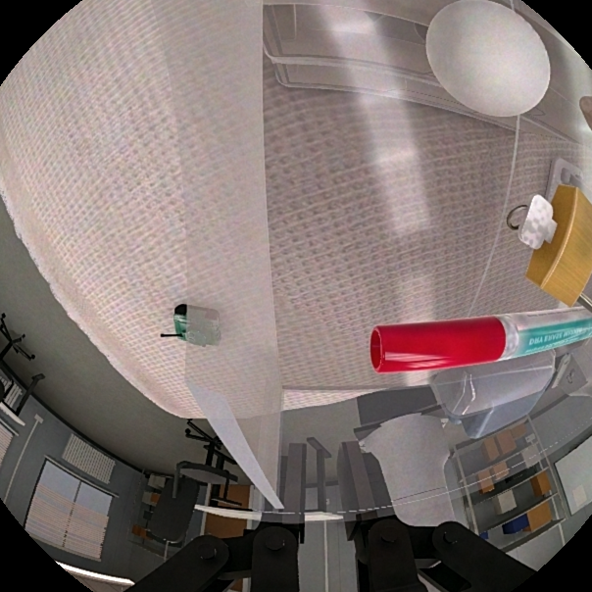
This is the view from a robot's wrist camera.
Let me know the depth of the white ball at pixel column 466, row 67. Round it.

0.02 metres

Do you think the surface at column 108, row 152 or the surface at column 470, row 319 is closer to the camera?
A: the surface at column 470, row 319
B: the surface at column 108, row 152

A: the surface at column 470, row 319

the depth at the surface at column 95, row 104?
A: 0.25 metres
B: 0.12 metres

B: 0.12 metres

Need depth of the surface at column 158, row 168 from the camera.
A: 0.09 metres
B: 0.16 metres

B: 0.16 metres

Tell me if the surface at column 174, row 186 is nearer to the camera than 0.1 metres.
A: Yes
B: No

B: No

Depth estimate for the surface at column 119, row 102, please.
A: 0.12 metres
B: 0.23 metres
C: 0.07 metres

A: 0.12 metres

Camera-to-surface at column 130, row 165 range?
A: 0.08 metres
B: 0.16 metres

B: 0.16 metres

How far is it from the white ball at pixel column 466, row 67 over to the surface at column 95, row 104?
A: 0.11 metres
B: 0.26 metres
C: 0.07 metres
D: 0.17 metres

B: 0.26 metres

